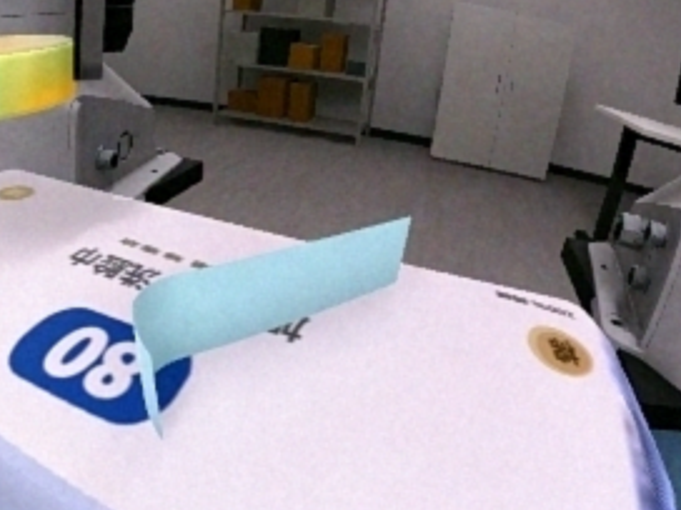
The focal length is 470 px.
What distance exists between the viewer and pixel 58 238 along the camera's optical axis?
0.349 feet

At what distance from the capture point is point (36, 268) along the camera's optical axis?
0.093 m

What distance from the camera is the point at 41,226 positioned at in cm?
11.0

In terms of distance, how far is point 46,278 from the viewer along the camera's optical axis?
9.0cm

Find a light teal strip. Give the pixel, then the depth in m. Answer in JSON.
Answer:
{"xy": [269, 278], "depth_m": 0.083}

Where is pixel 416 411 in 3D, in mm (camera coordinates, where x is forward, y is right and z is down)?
(75, 13, 26)

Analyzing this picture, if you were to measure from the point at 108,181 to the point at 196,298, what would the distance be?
0.289 m

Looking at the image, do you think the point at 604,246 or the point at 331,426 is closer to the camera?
the point at 331,426

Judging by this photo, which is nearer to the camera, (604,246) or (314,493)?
(314,493)

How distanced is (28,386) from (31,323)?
18 millimetres

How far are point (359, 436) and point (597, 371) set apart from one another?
0.179ft

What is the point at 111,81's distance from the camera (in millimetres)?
299

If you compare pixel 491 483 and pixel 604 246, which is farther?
pixel 604 246

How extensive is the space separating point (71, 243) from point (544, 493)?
0.115m

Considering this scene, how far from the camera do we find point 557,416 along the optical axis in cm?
7.6

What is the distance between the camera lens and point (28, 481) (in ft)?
0.169

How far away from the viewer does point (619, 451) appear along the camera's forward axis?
0.068m

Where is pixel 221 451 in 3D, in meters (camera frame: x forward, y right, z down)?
(0.062, -0.017, 0.028)
